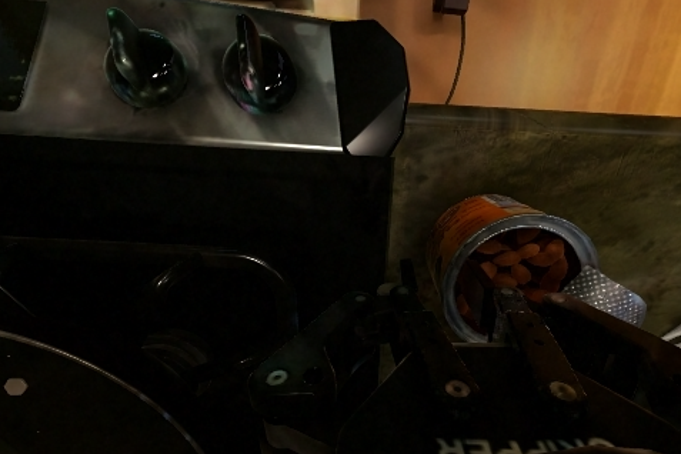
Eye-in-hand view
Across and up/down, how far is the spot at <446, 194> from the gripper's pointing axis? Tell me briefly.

You'd move 1.3 cm right and 3.8 cm up.

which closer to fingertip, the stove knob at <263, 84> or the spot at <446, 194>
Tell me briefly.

The spot at <446, 194>, it's closer.

